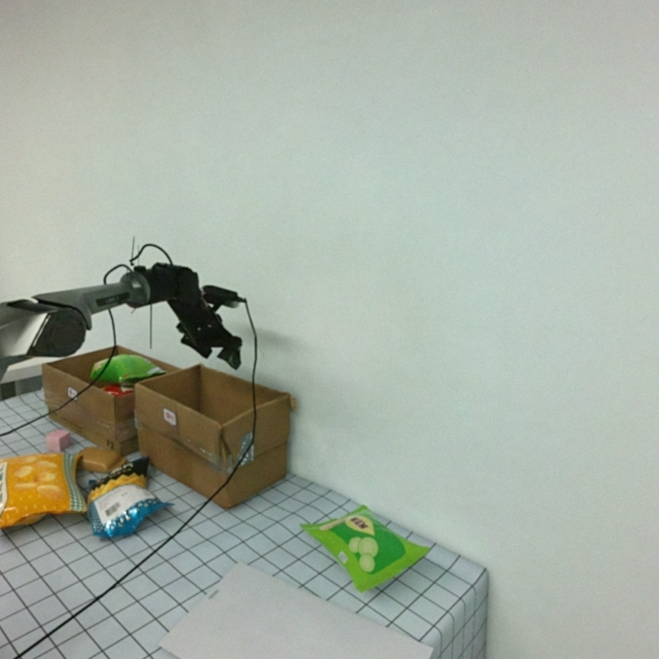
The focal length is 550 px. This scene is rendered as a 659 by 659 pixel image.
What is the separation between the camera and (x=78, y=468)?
3.789 feet

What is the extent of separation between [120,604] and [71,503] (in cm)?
23.7

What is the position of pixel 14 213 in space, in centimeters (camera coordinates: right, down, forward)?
(-103.4, -38.0, 181.0)

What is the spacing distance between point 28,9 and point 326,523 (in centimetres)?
158.7

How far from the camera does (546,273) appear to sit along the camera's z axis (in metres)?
0.798

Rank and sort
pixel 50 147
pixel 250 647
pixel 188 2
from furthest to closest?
pixel 50 147 → pixel 188 2 → pixel 250 647

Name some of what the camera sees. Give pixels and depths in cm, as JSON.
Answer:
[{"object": "green snack bag", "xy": [376, 545], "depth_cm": 86.9}]

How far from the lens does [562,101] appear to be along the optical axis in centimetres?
74.7

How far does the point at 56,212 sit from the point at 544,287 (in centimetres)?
142.6

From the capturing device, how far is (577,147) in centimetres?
74.5

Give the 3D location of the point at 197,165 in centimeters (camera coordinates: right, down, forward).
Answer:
(-29.1, -36.2, 121.8)

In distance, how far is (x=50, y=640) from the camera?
0.742 m

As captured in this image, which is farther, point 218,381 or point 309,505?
point 218,381

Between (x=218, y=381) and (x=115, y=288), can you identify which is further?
(x=218, y=381)

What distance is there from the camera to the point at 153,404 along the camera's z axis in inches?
43.80

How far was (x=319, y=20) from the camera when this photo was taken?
960 millimetres

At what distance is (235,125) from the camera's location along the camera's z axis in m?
1.127

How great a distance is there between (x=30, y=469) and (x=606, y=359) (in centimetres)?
98.7
